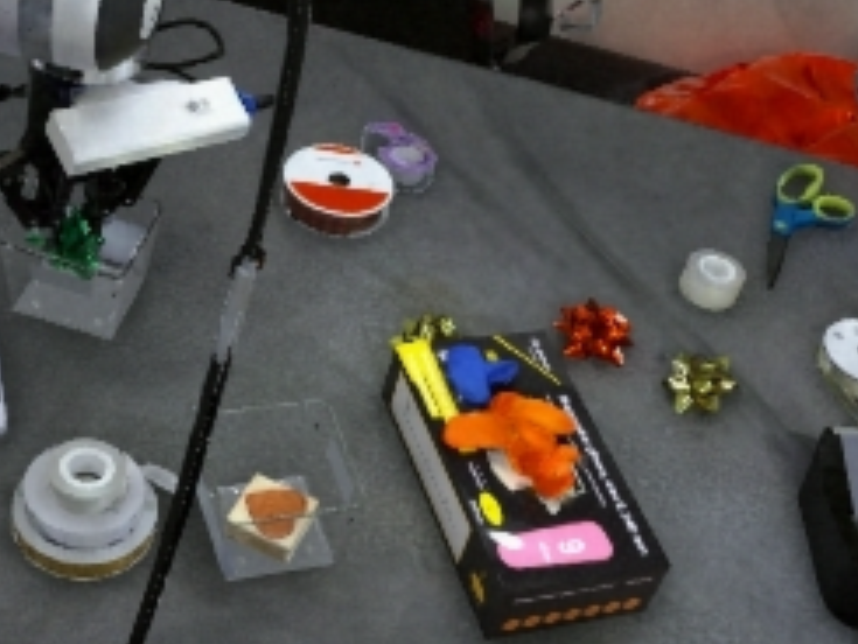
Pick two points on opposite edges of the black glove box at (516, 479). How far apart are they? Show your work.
True size ≈ 14.1 cm
Opposite edges: (434, 515), (605, 442)
Size in pixels = √((605 − 434)² + (515 − 442)²) = 186 px
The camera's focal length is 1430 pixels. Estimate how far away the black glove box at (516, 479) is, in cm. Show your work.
Depth = focal length × true size / size in pixels = 1430 × 14.1 / 186 = 108.4 cm
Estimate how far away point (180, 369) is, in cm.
113.2
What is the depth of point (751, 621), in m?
1.07
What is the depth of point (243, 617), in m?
0.99
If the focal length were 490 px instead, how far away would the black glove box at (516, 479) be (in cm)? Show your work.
Depth = focal length × true size / size in pixels = 490 × 14.1 / 186 = 37.1 cm
